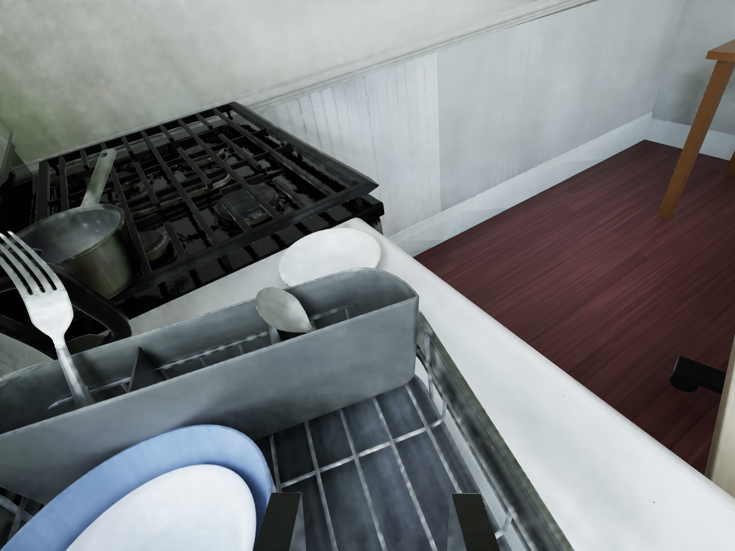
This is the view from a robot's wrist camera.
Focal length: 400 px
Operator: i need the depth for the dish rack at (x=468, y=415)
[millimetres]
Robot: Estimated at 275 millimetres.
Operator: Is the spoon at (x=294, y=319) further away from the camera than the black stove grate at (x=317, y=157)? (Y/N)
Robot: N
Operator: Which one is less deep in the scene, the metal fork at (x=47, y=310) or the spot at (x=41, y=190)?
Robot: Should be the metal fork at (x=47, y=310).
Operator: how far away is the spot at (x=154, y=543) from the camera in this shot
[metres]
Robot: About 0.265 metres from the camera.
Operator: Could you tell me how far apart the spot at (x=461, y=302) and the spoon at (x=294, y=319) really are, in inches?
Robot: It's about 9.8 inches.
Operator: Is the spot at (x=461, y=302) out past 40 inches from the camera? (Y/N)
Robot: N
